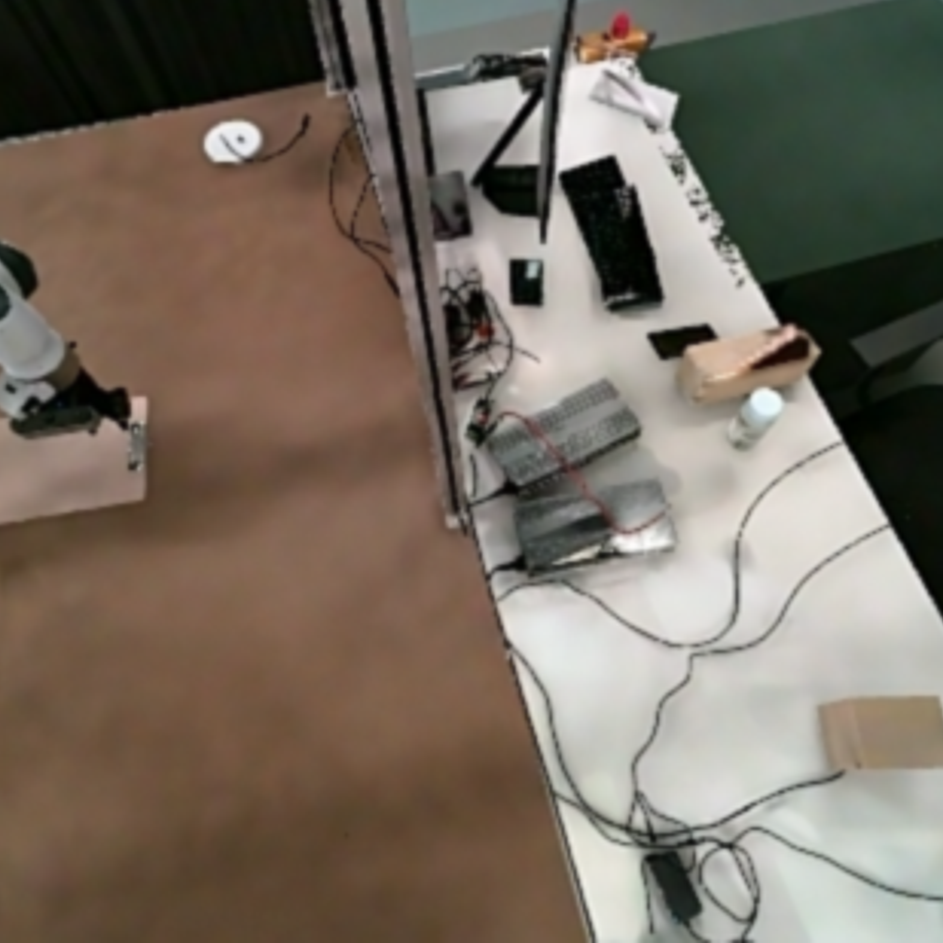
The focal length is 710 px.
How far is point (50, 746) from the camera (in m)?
1.111
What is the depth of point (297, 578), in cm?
122.3
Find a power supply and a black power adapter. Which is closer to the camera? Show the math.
Power supply: at (575, 416), depth ≈ 130.7 cm
Black power adapter: at (663, 874), depth ≈ 101.0 cm
Compare the depths: 101.0 < 130.7
Answer: black power adapter
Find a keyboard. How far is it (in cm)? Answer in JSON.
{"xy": [608, 172], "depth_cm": 160.2}
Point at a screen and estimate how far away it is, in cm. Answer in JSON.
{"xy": [523, 190], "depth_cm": 159.0}
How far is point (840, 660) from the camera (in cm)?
116.3
